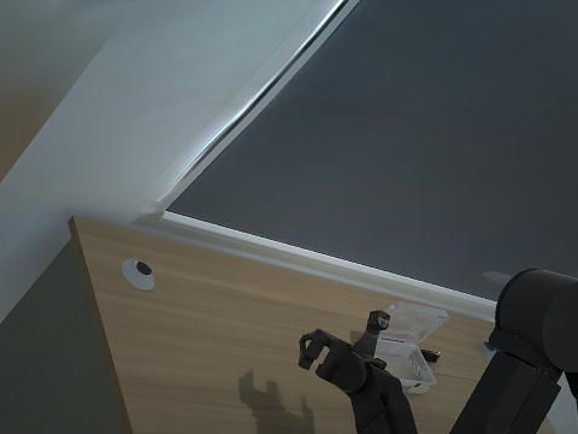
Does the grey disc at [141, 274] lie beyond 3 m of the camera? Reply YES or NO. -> NO.
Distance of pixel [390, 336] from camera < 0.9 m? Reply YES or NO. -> NO.
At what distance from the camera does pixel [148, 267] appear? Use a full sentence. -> In this image, the depth of pixel [148, 267] is roughly 1.80 m.
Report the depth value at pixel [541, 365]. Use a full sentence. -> The z-distance from the camera to pixel [541, 365] is 1.33 m.
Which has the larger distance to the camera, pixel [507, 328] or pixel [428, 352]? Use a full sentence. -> Of pixel [507, 328] and pixel [428, 352], the one with the larger depth is pixel [428, 352].
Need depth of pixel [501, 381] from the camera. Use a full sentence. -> Pixel [501, 381] is at a depth of 1.33 m.
